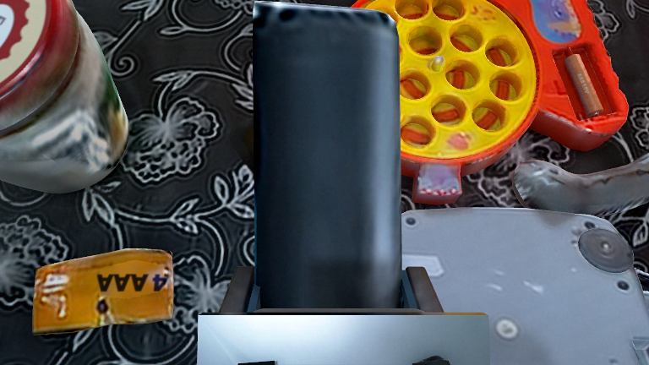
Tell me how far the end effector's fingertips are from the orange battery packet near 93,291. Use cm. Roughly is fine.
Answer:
Close to 22 cm.
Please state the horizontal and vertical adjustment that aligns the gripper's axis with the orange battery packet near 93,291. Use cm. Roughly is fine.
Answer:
Go 14 cm to the left and 8 cm down.
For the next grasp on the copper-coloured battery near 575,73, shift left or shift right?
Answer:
Right, judging by the image.
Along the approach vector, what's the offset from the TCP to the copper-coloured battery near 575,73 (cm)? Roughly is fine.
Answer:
I'd say 22 cm.
